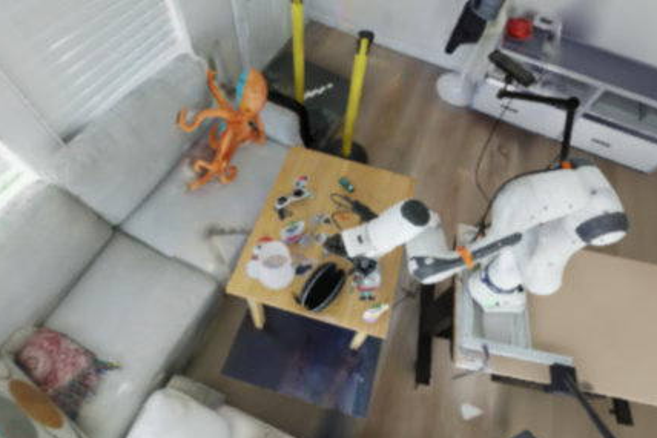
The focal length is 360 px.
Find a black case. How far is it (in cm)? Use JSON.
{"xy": [333, 283], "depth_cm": 113.9}
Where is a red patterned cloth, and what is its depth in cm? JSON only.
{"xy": [36, 351], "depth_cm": 136.0}
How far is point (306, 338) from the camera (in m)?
1.547
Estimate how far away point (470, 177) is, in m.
2.649
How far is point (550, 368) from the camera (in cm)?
132.2
